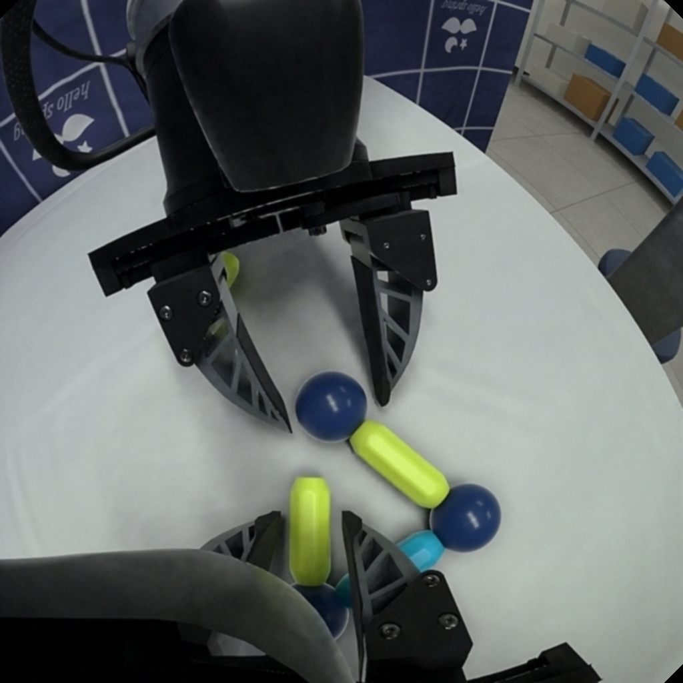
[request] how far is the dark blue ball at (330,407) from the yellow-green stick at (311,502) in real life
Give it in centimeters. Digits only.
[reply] 4.4
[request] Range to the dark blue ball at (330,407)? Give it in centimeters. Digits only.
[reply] 13.7
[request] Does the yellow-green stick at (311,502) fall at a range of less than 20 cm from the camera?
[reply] yes
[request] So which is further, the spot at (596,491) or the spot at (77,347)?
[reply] spot at (77,347)
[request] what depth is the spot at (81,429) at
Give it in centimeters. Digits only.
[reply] 16.1
